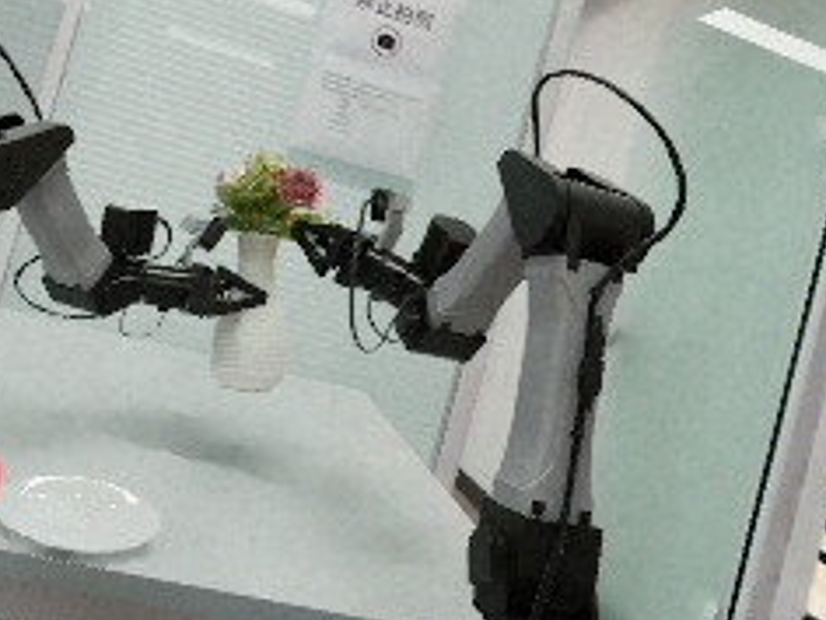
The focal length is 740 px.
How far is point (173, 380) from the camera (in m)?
1.336
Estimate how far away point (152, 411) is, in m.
1.111
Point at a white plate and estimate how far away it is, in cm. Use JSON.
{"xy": [120, 513], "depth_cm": 73.1}
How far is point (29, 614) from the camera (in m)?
0.645
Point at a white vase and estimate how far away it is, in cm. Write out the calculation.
Location: (257, 355)
Edges: (248, 234), (248, 392)
Size in the image = 392 − 234 = 158 px
Actual size ≈ 20.2 cm
Depth = focal length × actual size / size in the image = 740 × 20.2 / 158 = 94.6 cm
